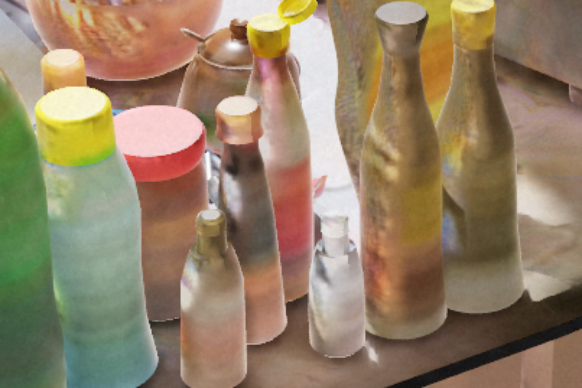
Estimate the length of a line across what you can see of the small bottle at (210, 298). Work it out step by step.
Physical span: about 4.6 cm
Endpoints: (180, 298), (244, 298)
Span in pixels = 244 - 180 = 64 px
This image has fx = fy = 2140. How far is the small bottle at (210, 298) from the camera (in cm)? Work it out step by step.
Distance from the camera = focal length * physical span / span in pixels = 2140 * 4.6 / 64 = 153.8 cm
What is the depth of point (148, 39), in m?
1.95
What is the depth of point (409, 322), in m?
1.63
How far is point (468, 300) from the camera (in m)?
1.66
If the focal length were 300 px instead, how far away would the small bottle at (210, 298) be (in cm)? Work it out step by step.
Distance from the camera = focal length * physical span / span in pixels = 300 * 4.6 / 64 = 21.6 cm
